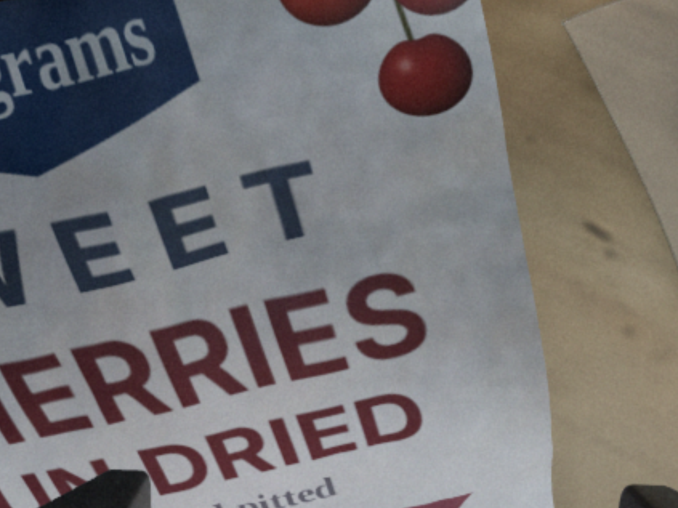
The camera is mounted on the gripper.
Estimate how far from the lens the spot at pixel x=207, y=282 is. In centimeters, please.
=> Somewhere near 15.9 centimeters.
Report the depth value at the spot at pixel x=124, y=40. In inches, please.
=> Somewhere near 5.5 inches.
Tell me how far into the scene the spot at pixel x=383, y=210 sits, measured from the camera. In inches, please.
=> Depth: 6.2 inches.
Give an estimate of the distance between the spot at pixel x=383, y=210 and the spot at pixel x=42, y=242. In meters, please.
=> That's roughly 0.048 meters.
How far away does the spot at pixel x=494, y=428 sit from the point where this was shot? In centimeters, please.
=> 18.1 centimeters from the camera.
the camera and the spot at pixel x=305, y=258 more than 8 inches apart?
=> nope
